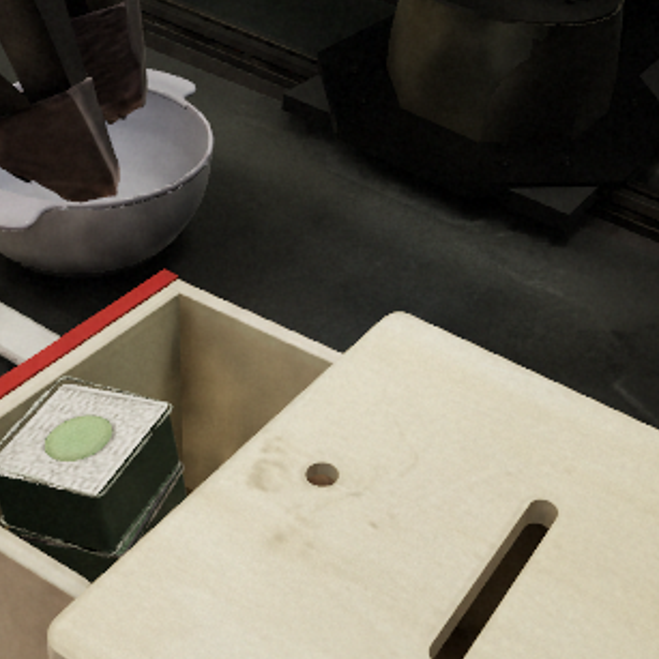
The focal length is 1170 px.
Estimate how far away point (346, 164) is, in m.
0.65
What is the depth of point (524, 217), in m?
0.63
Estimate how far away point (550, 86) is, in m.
0.63
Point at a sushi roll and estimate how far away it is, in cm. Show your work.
Pixel: (106, 473)
Edge pixels: (57, 542), (109, 387)
Apparent size = sqrt((109 - 57)**2 + (542 - 387)**2) = 163 px
True size ~ 4.5 cm
Depth = focal length * true size / apparent size = 1170 * 4.5 / 163 = 32.3 cm
